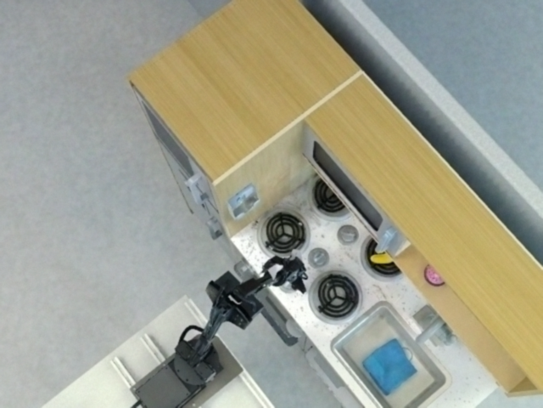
The tap spout near (421, 340) has a depth from the camera of 167 cm.
The blue cloth near (383, 366) sits 188 cm from the camera.
Checking pixel (153, 138) against the microwave door near (366, 207), the farther from the camera turns out to be pixel (153, 138).
Measured from the camera, the farther of pixel (125, 120) and pixel (357, 139) is pixel (125, 120).
